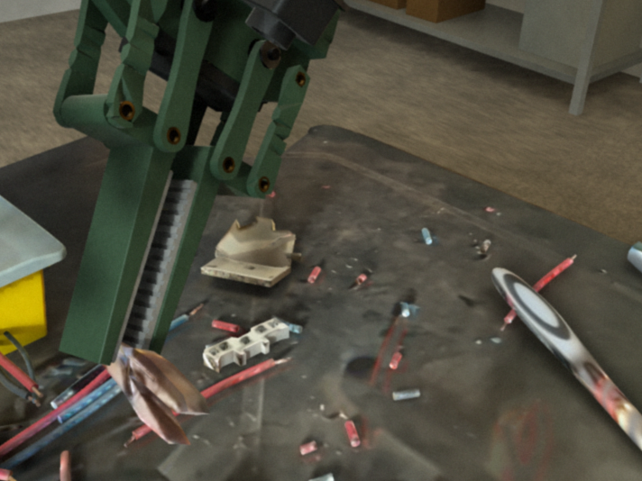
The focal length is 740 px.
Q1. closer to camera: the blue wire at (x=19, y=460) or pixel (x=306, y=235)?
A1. the blue wire at (x=19, y=460)

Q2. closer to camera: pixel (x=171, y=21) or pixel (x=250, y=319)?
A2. pixel (x=171, y=21)

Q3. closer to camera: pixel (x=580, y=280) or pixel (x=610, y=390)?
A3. pixel (x=610, y=390)

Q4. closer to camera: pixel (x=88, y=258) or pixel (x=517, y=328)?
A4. pixel (x=88, y=258)

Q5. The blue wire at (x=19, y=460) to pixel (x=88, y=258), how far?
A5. 8.4 cm

